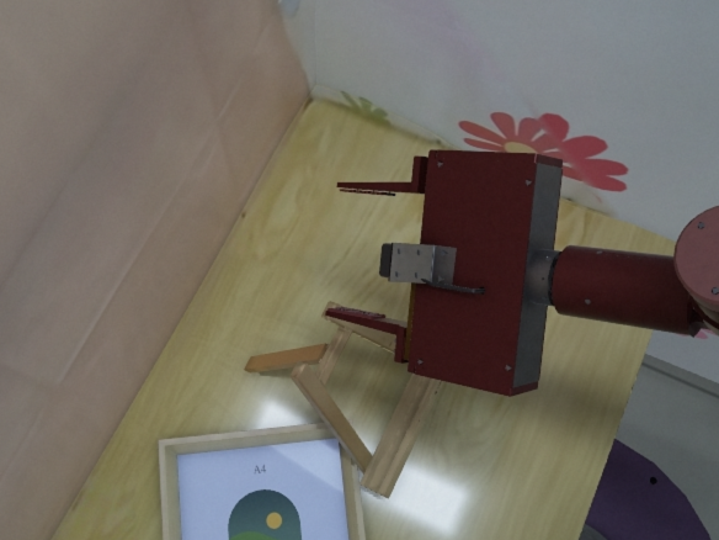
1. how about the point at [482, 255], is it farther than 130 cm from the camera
nope
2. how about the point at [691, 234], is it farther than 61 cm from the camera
nope
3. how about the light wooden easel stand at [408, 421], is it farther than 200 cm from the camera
nope
